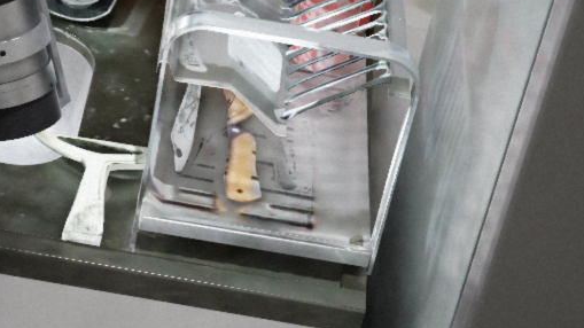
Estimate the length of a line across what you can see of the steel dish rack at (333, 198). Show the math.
Real size: about 26.5 cm
Edges: (158, 59), (418, 97)
Apparent size = sqrt((418 - 158)^2 + (97 - 59)^2) = 263 px
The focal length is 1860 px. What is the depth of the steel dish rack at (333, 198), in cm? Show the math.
Depth = focal length * real size / apparent size = 1860 * 26.5 / 263 = 187.4 cm
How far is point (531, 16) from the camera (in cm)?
169.0
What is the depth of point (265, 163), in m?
2.074
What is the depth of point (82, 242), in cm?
195.2
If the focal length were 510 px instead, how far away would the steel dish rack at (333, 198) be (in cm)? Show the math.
Depth = focal length * real size / apparent size = 510 * 26.5 / 263 = 51.4 cm
